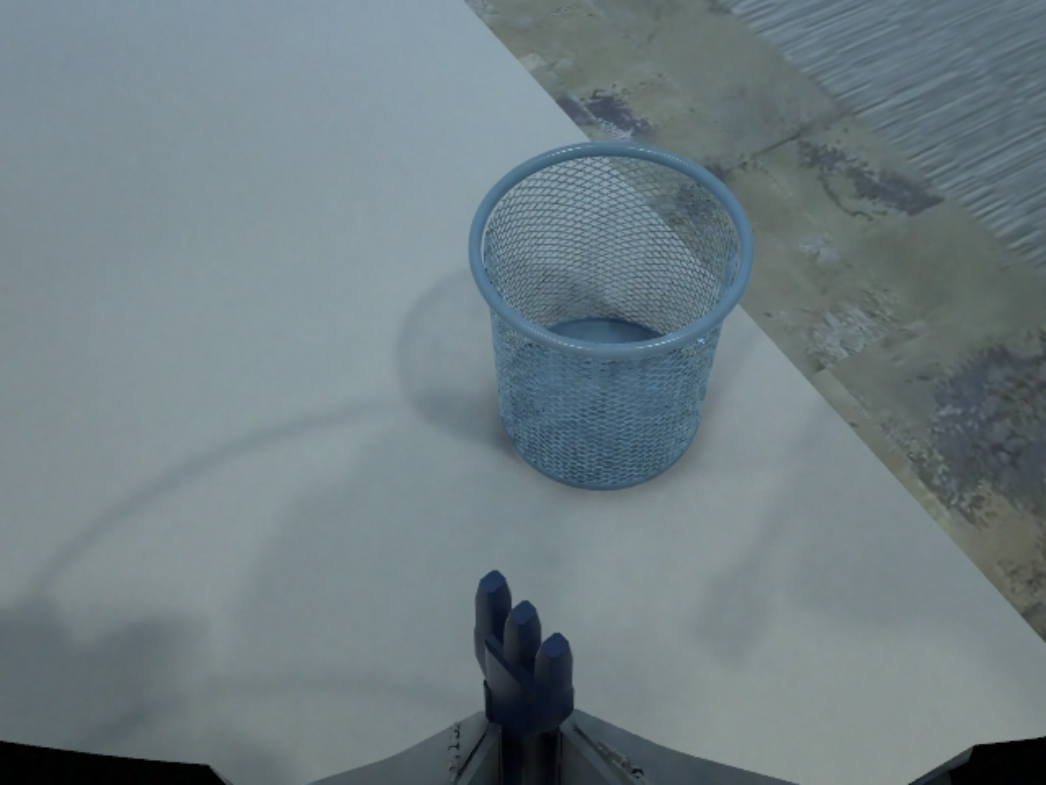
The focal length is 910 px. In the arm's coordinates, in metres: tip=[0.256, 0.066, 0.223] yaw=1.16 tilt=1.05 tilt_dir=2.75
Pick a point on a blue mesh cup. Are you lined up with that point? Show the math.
Blue mesh cup: pixel (633, 355)
Going straight down, the gripper lands: below the picture
Error right in the picture ≈ 0.028 m
Error up in the picture ≈ 0.126 m
Picture right, in the arm's axes = (cos(yaw), sin(yaw)) = (cos(1.16), sin(1.16)) = (0.399, 0.917)
Picture up, in the arm's axes = (-sin(yaw), cos(yaw)) = (-0.917, 0.399)
Move = error right × picture right + error up × picture up = 0.028 × (0.399, 0.917) + 0.126 × (-0.917, 0.399) = (-0.104, 0.076) m
Target = tip + move = (0.256, 0.066) + (-0.104, 0.076) = (0.152, 0.142) m
Distance to move = √((-0.104)² + 0.076²) = 0.129 m
Lined up (within 0.02 m)? 0.129 ≥ 0.02, so no
